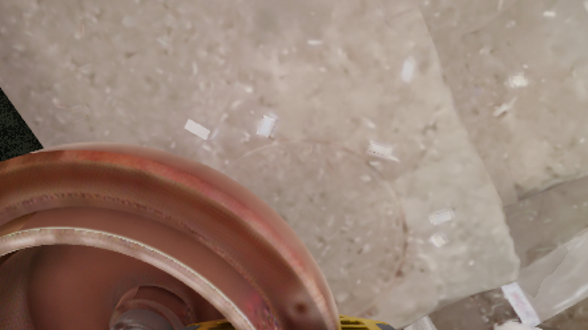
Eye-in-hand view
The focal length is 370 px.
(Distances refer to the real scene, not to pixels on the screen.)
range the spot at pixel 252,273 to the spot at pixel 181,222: 2.9 cm.
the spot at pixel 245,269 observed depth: 12.6 cm.
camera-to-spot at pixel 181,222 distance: 12.3 cm.
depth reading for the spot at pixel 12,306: 16.6 cm.
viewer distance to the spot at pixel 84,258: 16.5 cm.
